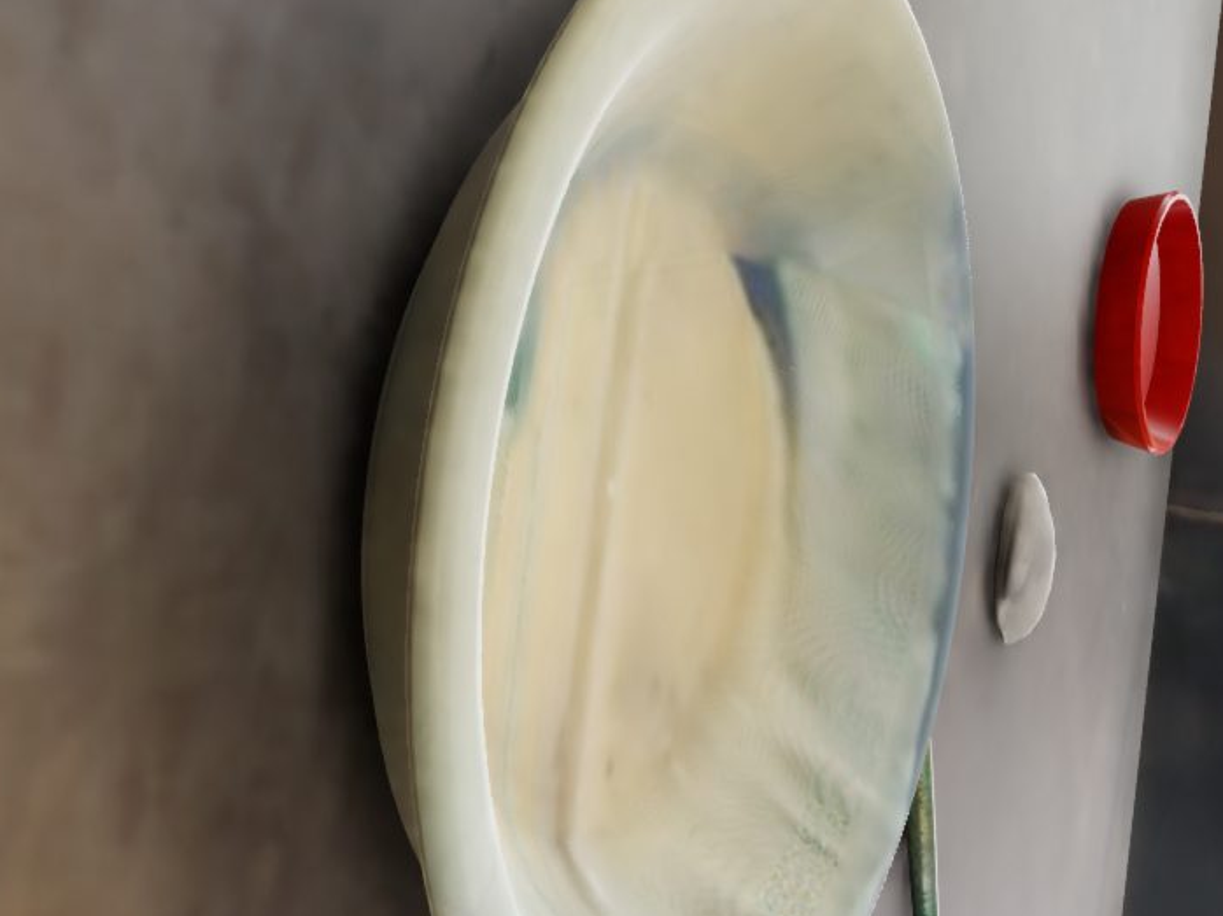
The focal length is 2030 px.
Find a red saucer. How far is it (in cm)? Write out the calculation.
Position in the image: (1164, 270)
Opposite edges: (1142, 449), (1154, 194)
Span in pixels = √((1154 - 1142)² + (449 - 194)²) = 255 px
Physical span ≈ 4.9 cm
Depth = focal length · physical span / span in pixels = 2030 · 4.9 / 255 = 39.0 cm
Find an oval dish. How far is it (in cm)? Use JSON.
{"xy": [640, 682], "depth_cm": 21.5}
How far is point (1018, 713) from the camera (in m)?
0.360
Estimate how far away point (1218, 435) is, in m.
0.449
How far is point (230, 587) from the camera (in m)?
0.163
